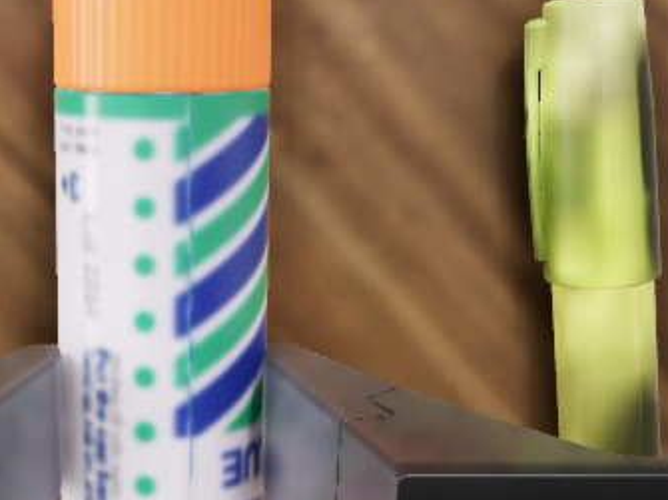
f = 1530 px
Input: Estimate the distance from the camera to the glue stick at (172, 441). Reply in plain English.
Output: The distance from the camera to the glue stick at (172, 441) is 17.8 cm.
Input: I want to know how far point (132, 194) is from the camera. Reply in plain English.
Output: The distance from the camera to point (132, 194) is 17.3 cm.
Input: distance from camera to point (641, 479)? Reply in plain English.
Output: Looking through the camera, point (641, 479) is about 12.3 cm away.
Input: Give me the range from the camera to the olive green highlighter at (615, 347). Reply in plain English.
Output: The olive green highlighter at (615, 347) is at a depth of 19.8 cm.
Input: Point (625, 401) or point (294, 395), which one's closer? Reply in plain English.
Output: In the depth comparison of point (294, 395) and point (625, 401), the closer one is point (294, 395).
